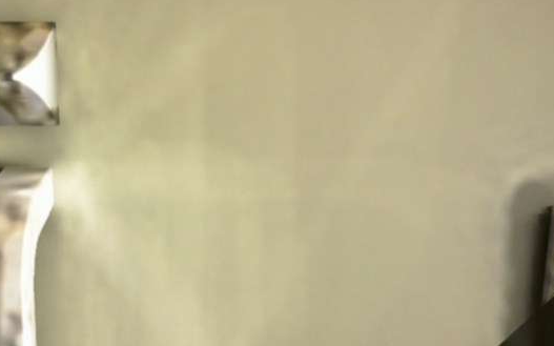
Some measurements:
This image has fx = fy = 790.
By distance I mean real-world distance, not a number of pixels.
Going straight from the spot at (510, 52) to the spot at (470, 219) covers 2.9 cm.
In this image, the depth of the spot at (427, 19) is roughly 13.6 cm.
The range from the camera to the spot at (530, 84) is 14.1 cm.
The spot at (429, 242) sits 14.3 cm from the camera.
